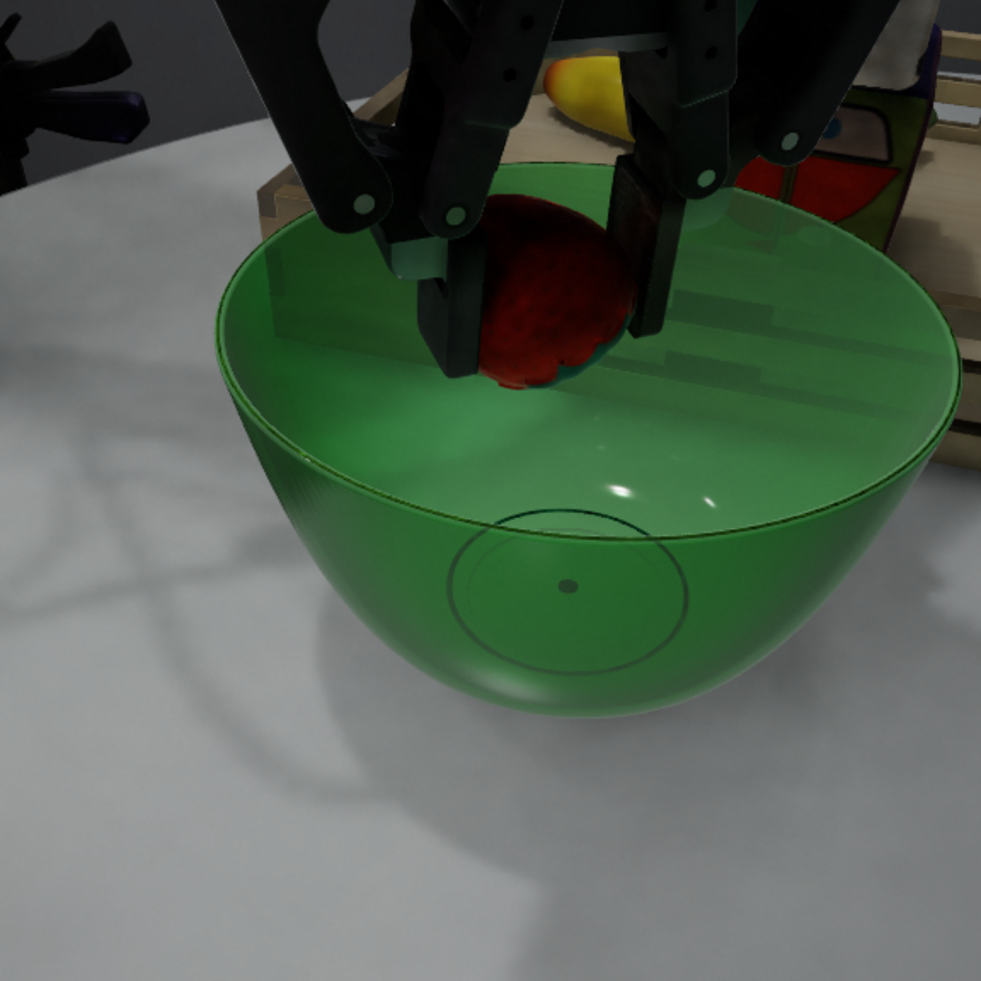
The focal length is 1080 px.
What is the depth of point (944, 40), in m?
0.502
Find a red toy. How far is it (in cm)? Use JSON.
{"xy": [571, 261], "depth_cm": 22.6}
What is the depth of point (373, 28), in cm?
144.0
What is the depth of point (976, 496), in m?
0.320
